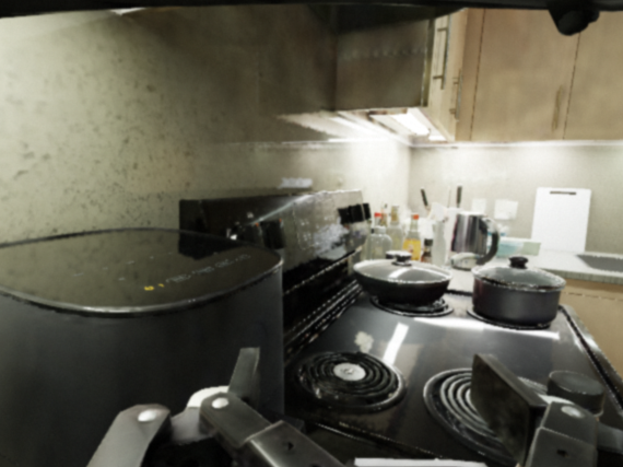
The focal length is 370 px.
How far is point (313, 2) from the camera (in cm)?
10.0
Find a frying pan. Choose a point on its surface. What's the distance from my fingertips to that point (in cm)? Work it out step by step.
Where the fingertips would meet: at (359, 357), depth ≈ 16.4 cm
Frying pan: at (409, 296), depth ≈ 91.1 cm
Ahead = object depth - fingertip depth = 91.1 - 16.4 = 74.7 cm
Right of the fingertips ≈ 24.4 cm
Down from the fingertips ≈ 7.9 cm
Straight-line distance = √(ahead² + right² + down²) = √(74.7² + 24.4² + 7.9²) = 79.0 cm
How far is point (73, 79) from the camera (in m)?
0.446
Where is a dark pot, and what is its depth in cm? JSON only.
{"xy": [537, 308], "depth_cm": 81.0}
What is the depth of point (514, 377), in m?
0.130
